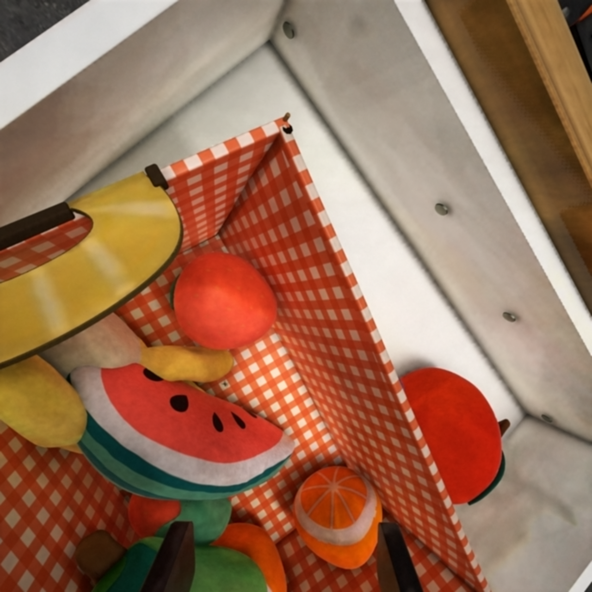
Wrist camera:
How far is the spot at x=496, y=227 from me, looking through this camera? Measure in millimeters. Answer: Approximately 183 millimeters.
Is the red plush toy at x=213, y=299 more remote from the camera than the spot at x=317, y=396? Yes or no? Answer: no
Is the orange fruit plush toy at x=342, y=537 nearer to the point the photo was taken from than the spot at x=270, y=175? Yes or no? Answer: no
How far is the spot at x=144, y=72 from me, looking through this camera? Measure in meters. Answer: Approximately 0.137 meters.
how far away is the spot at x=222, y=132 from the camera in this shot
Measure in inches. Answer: Close to 8.3 inches.
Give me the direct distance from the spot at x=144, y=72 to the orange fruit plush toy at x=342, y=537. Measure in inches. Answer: Straight line: 9.9 inches.
